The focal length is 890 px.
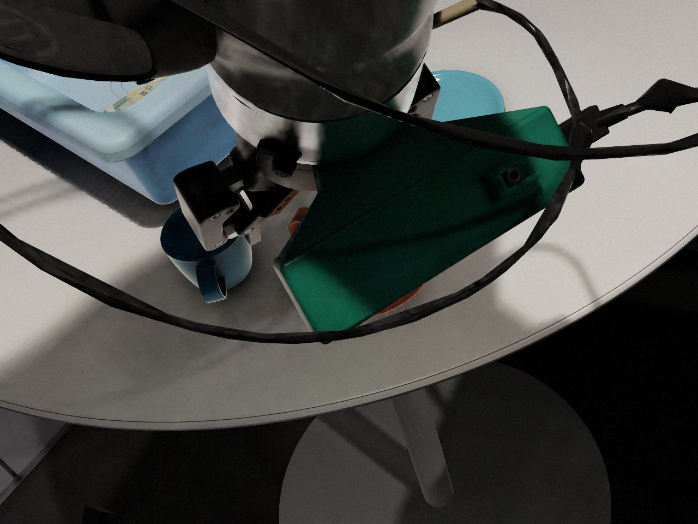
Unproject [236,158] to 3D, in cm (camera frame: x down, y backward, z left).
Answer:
(-5.0, -43.3, 5.5)

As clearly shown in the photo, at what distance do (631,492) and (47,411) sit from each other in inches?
48.89

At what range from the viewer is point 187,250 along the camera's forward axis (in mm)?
621

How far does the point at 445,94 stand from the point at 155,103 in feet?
0.74

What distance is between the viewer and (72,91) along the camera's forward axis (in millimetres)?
731

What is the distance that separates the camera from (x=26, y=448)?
181.8cm

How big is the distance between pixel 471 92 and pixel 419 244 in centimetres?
35.0

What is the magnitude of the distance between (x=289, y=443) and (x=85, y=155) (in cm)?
115.3

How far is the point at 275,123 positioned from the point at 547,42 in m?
0.14

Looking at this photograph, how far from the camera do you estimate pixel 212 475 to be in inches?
68.95

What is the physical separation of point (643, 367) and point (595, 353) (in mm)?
93

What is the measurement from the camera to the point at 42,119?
62.2cm

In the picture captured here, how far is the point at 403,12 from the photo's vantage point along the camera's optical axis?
25.9 centimetres

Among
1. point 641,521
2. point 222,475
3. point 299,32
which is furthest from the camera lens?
point 222,475

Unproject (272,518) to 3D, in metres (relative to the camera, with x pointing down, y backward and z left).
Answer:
(0.480, -1.667, 0.143)

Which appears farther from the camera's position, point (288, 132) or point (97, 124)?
point (97, 124)

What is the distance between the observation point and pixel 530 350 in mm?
1787

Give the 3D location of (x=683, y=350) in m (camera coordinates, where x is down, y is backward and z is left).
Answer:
(0.171, -1.716, -0.645)

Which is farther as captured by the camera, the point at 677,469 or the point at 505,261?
the point at 677,469

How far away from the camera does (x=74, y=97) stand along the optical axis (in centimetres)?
72.5

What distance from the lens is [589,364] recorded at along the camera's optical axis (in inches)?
68.42

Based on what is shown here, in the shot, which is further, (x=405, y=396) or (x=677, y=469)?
(x=677, y=469)

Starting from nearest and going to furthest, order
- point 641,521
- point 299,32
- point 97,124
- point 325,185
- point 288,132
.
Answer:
point 299,32 < point 288,132 < point 325,185 < point 97,124 < point 641,521
